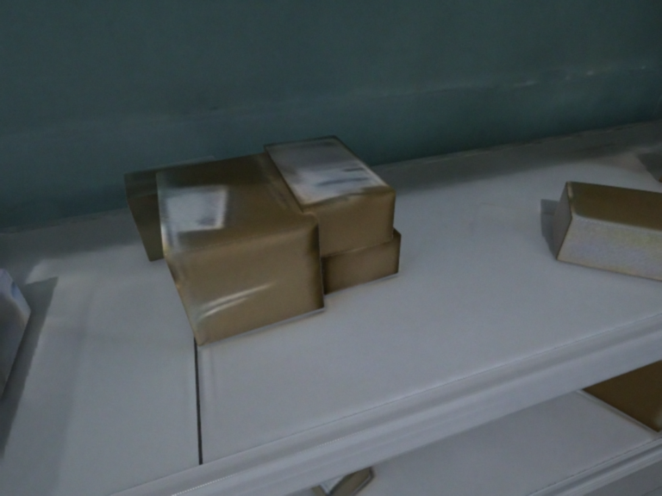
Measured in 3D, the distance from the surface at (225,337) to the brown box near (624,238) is 384 mm.
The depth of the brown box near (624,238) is 372 mm.
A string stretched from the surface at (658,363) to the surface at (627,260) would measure 318 mm.
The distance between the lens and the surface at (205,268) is 289 mm.
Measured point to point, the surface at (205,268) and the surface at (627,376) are 682 mm apart.
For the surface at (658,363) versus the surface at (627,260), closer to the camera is the surface at (627,260).
